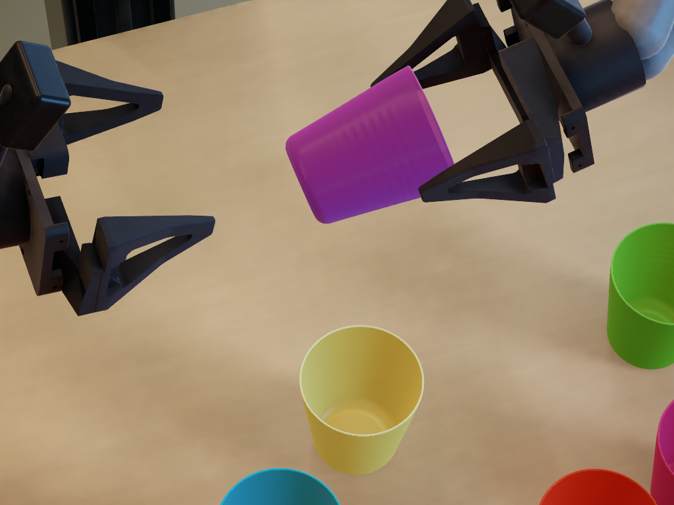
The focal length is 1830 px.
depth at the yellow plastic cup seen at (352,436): 111 centimeters
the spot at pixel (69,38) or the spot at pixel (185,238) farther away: the spot at pixel (69,38)
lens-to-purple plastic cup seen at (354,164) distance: 104 centimeters
